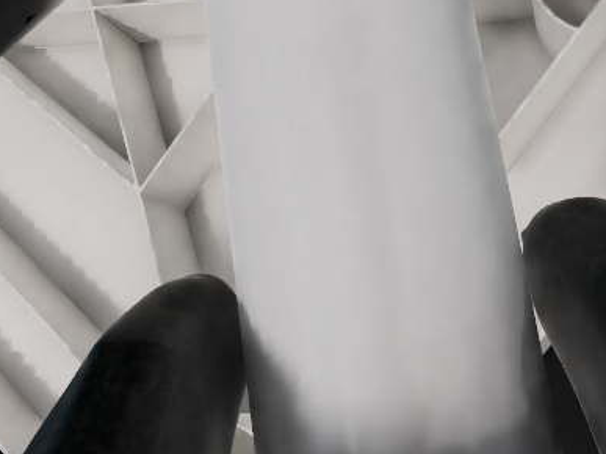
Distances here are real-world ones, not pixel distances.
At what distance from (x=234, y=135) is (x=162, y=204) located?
0.258 m

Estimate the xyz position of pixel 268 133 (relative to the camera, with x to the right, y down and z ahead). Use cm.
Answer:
(-0.4, -1.1, 8.7)

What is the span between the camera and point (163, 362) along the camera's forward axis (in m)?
0.080

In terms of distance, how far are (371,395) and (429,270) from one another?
0.015m

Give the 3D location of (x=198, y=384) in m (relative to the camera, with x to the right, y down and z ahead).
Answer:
(-0.013, 0.019, 0.087)

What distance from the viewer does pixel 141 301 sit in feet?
0.311

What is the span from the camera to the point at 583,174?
0.291 metres

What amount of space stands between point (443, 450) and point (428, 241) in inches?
0.88

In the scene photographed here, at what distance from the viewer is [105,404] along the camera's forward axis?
0.072 metres

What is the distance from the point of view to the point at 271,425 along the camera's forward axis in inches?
3.35

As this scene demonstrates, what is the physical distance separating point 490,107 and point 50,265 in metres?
0.333

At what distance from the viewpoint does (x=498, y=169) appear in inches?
3.55

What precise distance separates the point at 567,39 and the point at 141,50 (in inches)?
8.64

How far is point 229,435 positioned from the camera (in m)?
0.095

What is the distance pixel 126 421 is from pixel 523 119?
9.39 inches

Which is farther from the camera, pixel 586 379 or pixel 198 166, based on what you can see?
pixel 198 166

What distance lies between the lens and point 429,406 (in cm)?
7.7

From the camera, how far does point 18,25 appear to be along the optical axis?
0.111 meters

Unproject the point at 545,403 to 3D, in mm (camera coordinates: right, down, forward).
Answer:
(29, 21, 85)

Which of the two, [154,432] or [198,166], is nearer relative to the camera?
[154,432]
